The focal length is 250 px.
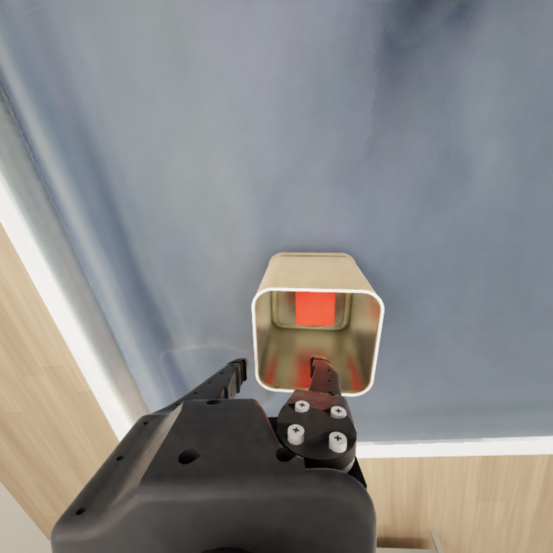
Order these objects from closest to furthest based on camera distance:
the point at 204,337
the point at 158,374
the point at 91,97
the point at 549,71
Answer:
the point at 549,71 < the point at 91,97 < the point at 204,337 < the point at 158,374

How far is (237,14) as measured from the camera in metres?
0.160

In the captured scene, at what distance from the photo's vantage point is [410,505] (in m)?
1.398

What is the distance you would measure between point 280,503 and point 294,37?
9.04 inches

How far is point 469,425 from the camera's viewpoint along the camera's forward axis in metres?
0.256

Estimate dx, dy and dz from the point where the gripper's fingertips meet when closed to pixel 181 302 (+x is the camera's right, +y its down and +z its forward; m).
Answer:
(-0.089, -0.026, 0.093)

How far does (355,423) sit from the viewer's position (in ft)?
0.886

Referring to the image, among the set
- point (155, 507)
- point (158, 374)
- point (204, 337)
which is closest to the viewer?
point (155, 507)

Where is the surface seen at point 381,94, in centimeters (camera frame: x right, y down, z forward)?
(7.1, -12.3, 16.7)

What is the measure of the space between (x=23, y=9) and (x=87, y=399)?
1706mm

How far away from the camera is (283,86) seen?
0.171 meters

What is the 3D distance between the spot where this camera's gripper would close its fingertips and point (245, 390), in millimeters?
146

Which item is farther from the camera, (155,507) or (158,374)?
(158,374)

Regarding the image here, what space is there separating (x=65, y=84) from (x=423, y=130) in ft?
0.863

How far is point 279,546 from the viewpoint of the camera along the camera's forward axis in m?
0.047

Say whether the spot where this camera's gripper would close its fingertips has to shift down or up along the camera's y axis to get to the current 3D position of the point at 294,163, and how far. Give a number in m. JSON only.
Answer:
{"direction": "up", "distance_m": 0.138}

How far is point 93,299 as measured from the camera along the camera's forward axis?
0.769ft

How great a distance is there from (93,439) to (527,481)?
2381mm

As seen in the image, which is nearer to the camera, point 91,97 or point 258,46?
point 258,46

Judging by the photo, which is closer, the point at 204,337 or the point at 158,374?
the point at 204,337

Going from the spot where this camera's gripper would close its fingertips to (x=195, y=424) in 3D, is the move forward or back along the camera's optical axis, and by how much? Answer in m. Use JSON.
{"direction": "back", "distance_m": 0.083}

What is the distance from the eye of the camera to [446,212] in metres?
0.188

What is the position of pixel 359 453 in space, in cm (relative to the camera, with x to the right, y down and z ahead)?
(9.7, 20.7, 28.7)

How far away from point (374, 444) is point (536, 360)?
0.179 meters

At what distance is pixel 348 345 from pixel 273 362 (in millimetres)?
64

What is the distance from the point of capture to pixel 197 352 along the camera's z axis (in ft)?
0.847

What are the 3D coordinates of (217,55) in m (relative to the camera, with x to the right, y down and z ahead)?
(-0.041, -0.151, 0.168)
